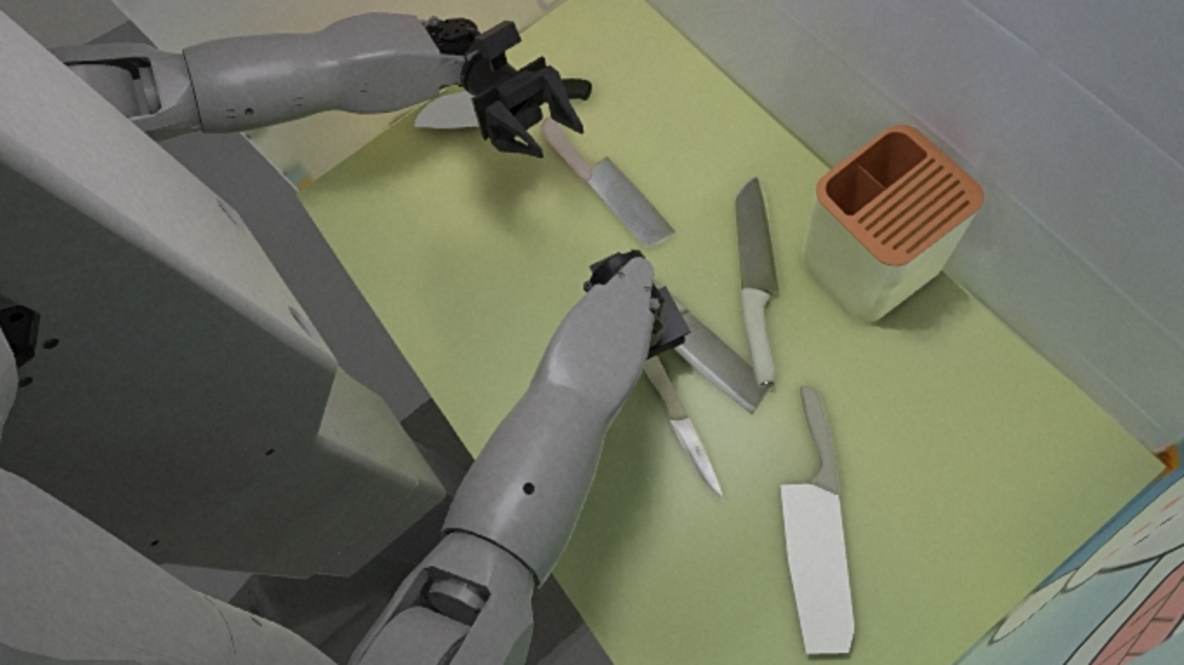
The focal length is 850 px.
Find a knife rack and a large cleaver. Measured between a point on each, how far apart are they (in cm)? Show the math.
Knife rack: at (860, 205), depth ≈ 104.6 cm
Large cleaver: at (823, 542), depth ≈ 97.7 cm
Difference in the image plane ≈ 39.6 cm
Depth difference = 104.6 - 97.7 = 6.9 cm
Straight-line distance = √(difference in the image plane² + depth difference²) = √(39.6² + 6.9²) = 40.2 cm
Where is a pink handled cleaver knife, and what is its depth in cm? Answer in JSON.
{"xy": [618, 202], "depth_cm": 120.7}
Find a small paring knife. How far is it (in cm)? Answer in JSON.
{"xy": [660, 377], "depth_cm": 108.8}
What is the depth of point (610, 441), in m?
1.076
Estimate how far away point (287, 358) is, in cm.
57.4
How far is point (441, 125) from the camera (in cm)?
129.9
